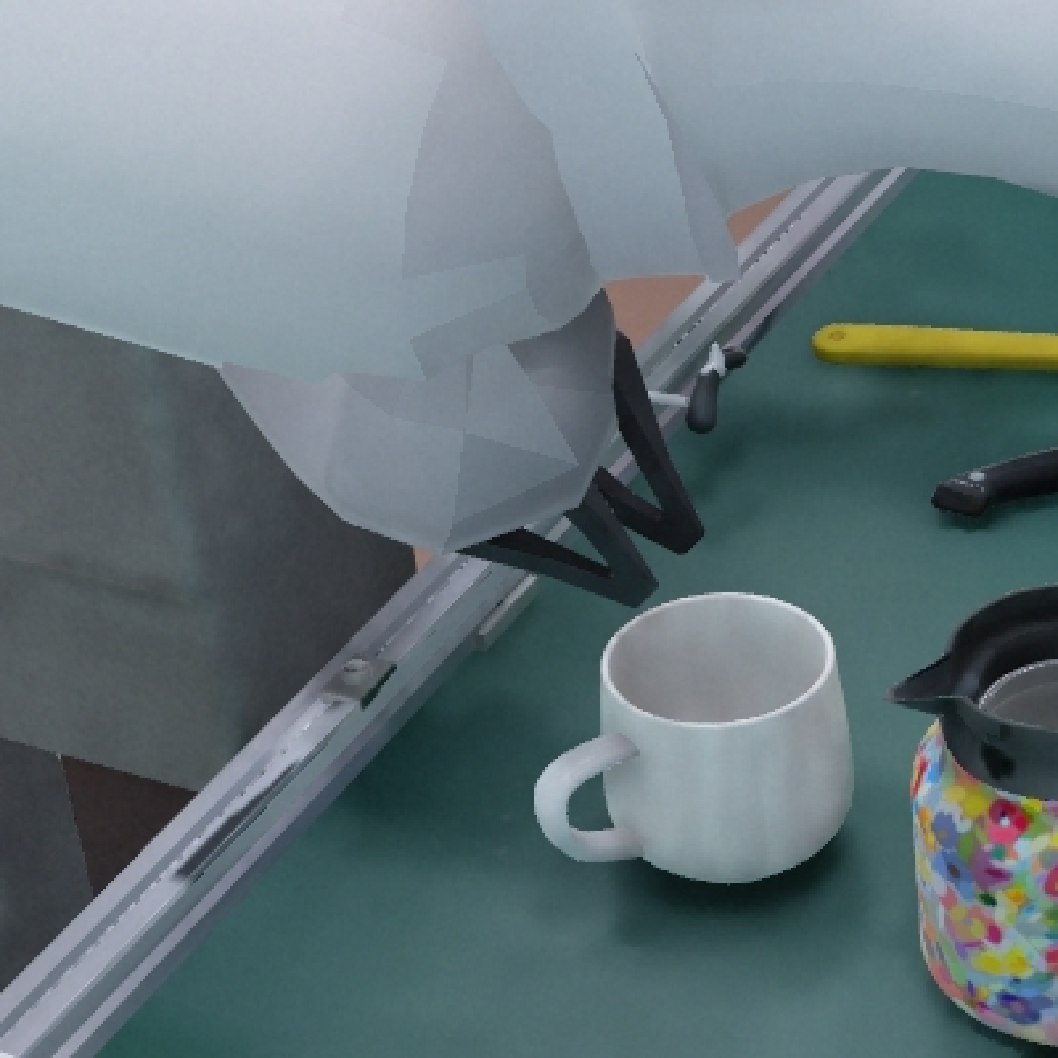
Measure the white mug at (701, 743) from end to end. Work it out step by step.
Actual size ~ 11.0 cm
Opposite edges: (680, 875), (727, 592)
Apparent size = sqrt((727 - 680)**2 + (875 - 592)**2) = 287 px
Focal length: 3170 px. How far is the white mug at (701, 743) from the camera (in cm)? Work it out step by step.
Depth = focal length * actual size / apparent size = 3170 * 11.0 / 287 = 121.5 cm
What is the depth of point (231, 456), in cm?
139.0
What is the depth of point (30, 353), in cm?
135.6
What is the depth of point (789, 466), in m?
1.43
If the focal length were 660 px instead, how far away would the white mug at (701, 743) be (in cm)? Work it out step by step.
Depth = focal length * actual size / apparent size = 660 * 11.0 / 287 = 25.3 cm
